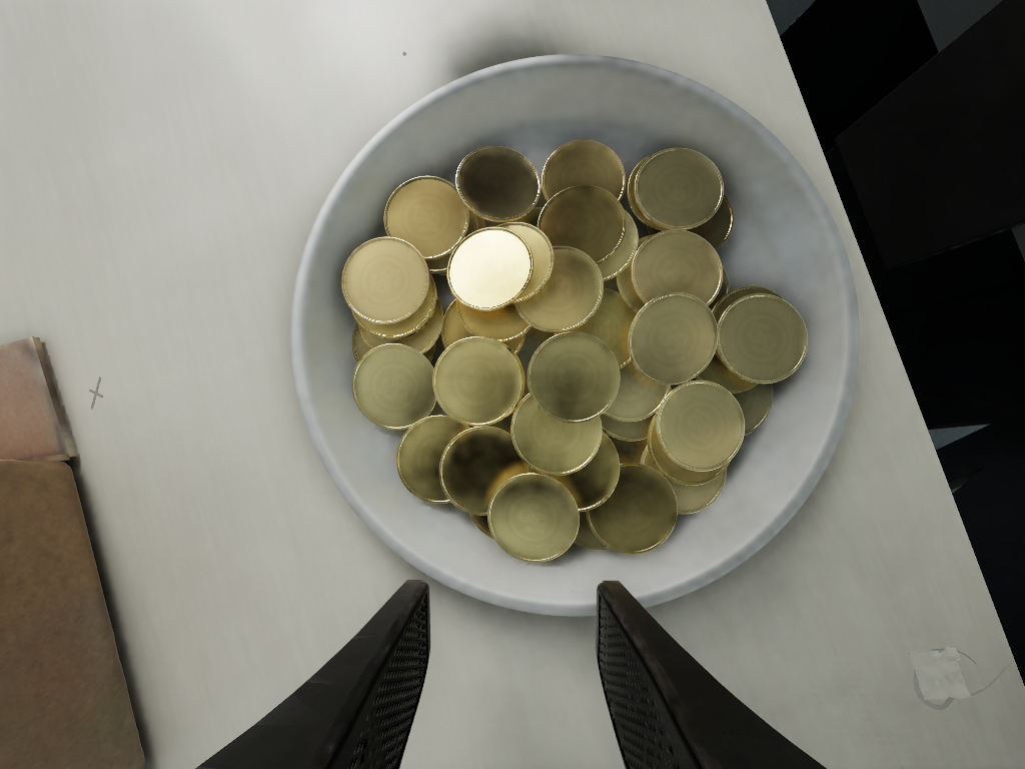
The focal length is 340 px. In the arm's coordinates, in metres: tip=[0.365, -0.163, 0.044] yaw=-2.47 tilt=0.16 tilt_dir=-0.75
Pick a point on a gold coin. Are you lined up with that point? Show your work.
Gold coin: at (627, 431)
Going straight down, the gripper lands at: (515, 551)
Error right in the picture: about 0.042 m
Error up in the picture: about 0.045 m
Picture right, in the arm's axes = (cos(yaw), sin(yaw)) = (cos(-2.47), sin(-2.47)) = (-0.783, -0.622)
Picture up, in the arm's axes = (-sin(yaw), cos(yaw)) = (0.622, -0.783)
Move = error right * picture right + error up * picture up = 0.042 * (-0.783, -0.622) + 0.045 * (0.622, -0.783) = (-0.005, -0.061) m
New position = tip + move = (0.365, -0.163) + (-0.005, -0.061) = (0.360, -0.224) m
Length of the move = sqrt((-0.005)^2 + (-0.061)^2) = 0.061 m
Lined up (within 0.02 m)? 0.061 >= 0.02, so no
